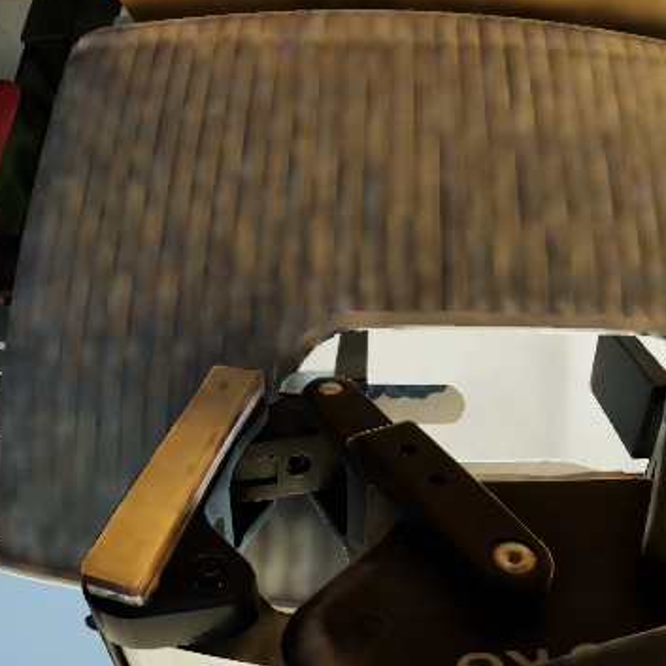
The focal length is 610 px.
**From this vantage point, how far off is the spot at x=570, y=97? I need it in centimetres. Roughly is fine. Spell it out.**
fifteen centimetres

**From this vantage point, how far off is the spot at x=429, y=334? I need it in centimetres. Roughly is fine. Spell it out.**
fifty-one centimetres

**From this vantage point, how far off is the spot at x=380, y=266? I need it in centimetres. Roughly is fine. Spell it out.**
fourteen centimetres

